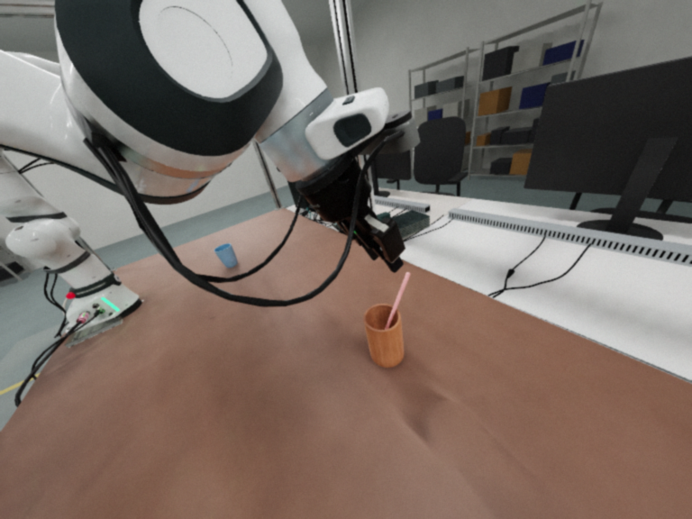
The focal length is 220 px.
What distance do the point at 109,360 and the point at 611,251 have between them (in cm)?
164.1

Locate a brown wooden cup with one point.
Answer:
(374,316)

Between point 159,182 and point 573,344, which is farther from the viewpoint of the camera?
point 573,344

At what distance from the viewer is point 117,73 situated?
99 millimetres

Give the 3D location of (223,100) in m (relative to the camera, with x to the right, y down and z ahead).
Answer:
(-0.068, -0.089, 0.122)

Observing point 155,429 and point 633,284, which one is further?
point 633,284

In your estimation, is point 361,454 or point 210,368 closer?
point 361,454

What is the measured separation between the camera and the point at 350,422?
42.8 centimetres

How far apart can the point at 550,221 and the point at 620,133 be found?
0.332m

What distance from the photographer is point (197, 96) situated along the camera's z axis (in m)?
0.114

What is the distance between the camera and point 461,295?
646mm

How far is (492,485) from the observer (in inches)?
12.79

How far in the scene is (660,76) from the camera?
0.578m

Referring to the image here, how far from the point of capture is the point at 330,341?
1.958 feet

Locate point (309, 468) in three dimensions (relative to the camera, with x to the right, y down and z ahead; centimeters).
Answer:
(-6.4, 36.5, 38.0)

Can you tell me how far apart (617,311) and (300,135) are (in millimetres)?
807

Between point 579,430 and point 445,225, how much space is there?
831 millimetres

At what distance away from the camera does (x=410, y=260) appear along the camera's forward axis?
865mm
